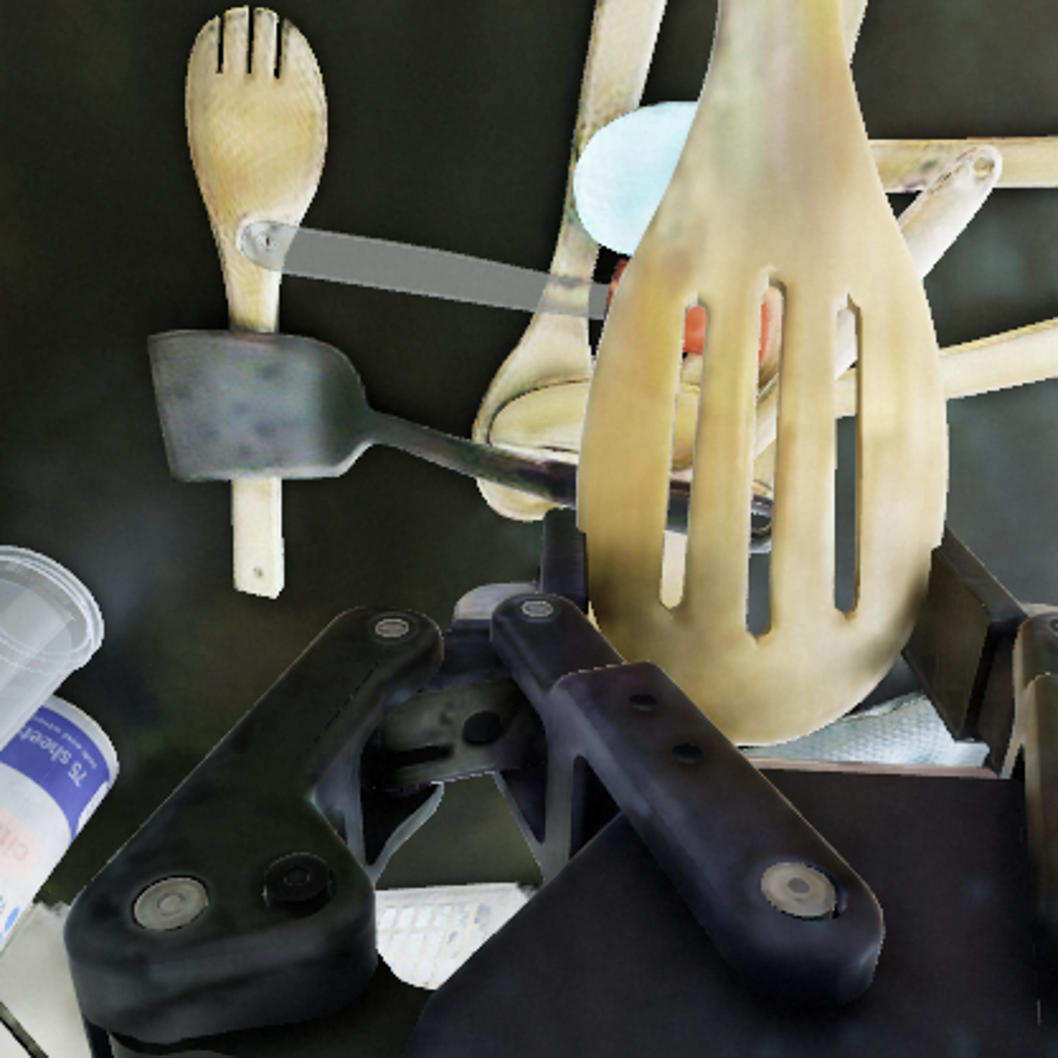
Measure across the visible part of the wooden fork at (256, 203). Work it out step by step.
True span: about 13.8 cm
Opposite edges: (256, 7), (256, 331)
Apparent span = 331 - 7 = 324 px
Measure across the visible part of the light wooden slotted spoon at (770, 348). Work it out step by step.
True span: about 5.4 cm
Opposite edges: (599, 348), (938, 348)
Apparent span = 938 - 599 = 339 px
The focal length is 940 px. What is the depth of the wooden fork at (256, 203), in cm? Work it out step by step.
Distance = focal length * true span / apparent span = 940 * 13.8 / 324 = 40.0 cm
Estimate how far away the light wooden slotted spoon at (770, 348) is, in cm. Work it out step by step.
Distance = focal length * true span / apparent span = 940 * 5.4 / 339 = 15.0 cm
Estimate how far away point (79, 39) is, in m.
0.403
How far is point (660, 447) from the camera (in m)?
0.145
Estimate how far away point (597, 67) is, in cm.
36.8
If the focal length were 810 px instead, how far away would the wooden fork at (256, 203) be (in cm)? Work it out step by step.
Distance = focal length * true span / apparent span = 810 * 13.8 / 324 = 34.5 cm
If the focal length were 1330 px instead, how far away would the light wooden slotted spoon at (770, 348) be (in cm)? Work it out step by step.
Distance = focal length * true span / apparent span = 1330 * 5.4 / 339 = 21.2 cm
